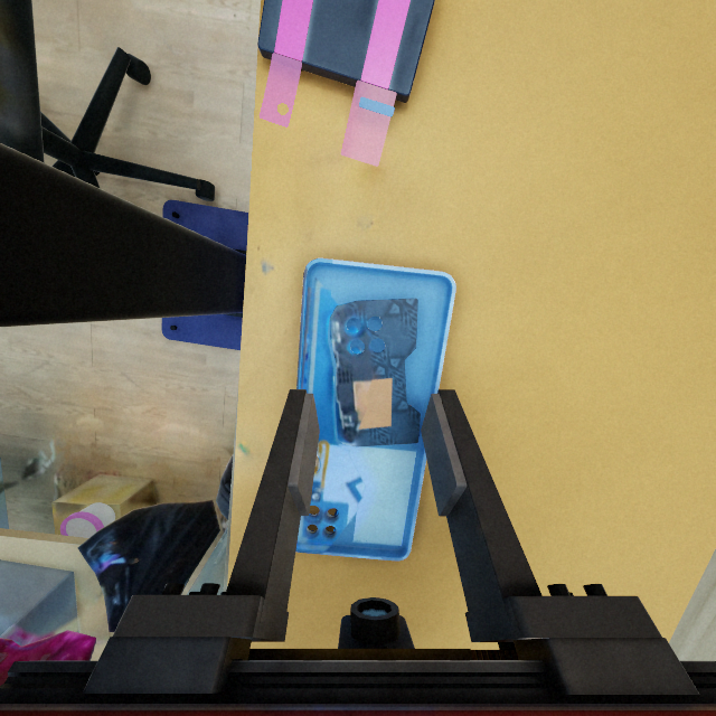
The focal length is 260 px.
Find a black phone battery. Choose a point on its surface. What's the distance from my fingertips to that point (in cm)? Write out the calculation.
Where the fingertips would meet: at (371, 414), depth: about 11.2 cm
Black phone battery: at (378, 45), depth: about 10.5 cm
Ahead = object depth - fingertip depth = 10.5 - 11.2 = -0.7 cm
Right of the fingertips: about 0.3 cm
Down from the fingertips: about -15.1 cm
Total distance = sqrt(ahead^2 + right^2 + down^2) = sqrt((-0.7)^2 + 0.3^2 + (-15.1)^2) = 15.1 cm
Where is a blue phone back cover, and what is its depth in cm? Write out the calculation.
Location: (387, 499)
Edge pixels: (349, 557), (381, 265)
Span in pixels = sqrt((381 - 349)^2 + (557 - 265)^2) = 294 px
Real span: about 16.6 cm
Depth = focal length * real span / span in pixels = 260 * 16.6 / 294 = 14.7 cm
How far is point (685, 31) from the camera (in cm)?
11.0
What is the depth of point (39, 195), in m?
0.253
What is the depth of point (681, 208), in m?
0.124
